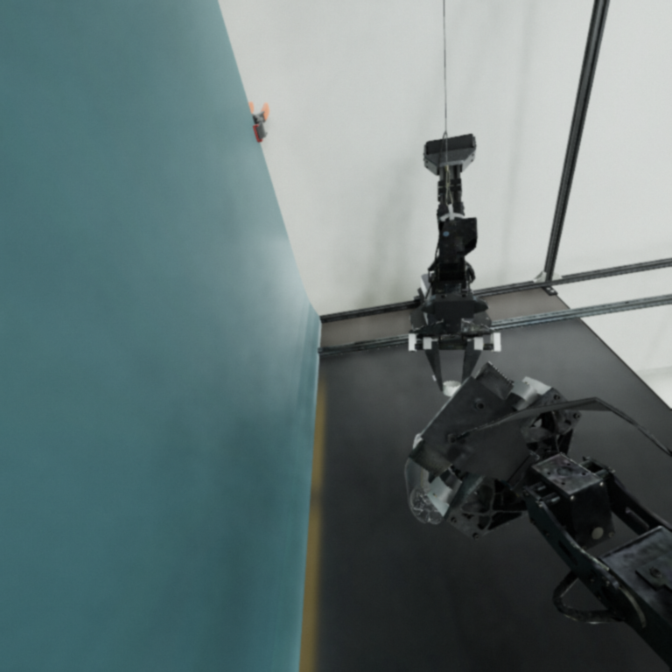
Give me the range from the camera to pixel (475, 310). Spell it out.
four hundred ninety-four millimetres

please estimate depth for pixel (612, 599)
Spell it out.
one hundred eighty-seven millimetres

How far is pixel (476, 360) located from pixel (475, 310)? Spell it out.
one hundred ten millimetres

